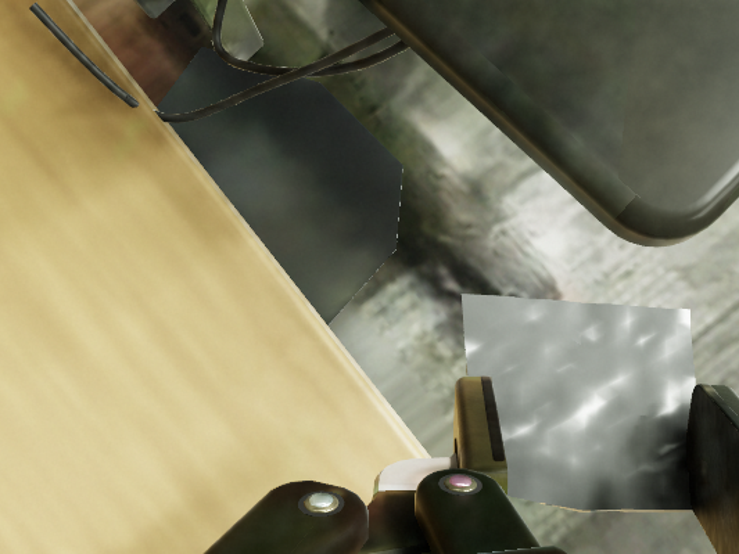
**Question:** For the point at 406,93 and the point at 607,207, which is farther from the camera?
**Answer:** The point at 406,93

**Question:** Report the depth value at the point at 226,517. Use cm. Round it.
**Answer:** 30 centimeters

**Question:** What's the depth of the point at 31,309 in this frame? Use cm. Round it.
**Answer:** 31 centimeters

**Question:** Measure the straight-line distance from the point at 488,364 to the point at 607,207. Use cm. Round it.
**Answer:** 7 centimeters

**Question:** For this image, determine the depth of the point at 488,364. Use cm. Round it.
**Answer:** 17 centimeters

